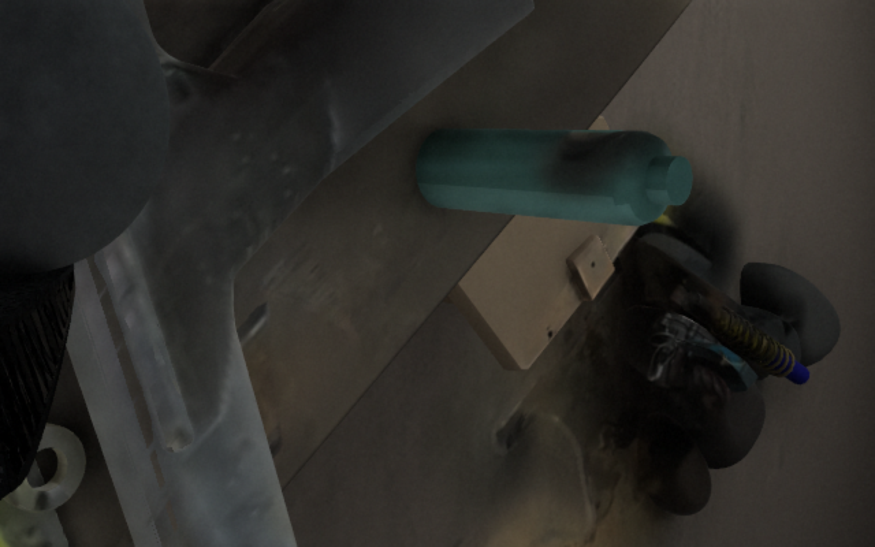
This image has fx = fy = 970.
In the end effector frame, the vertical misalignment between the approach axis and the ring is 10.8 cm down.
The gripper's remaining advance to be level with the ring is 9.9 cm.
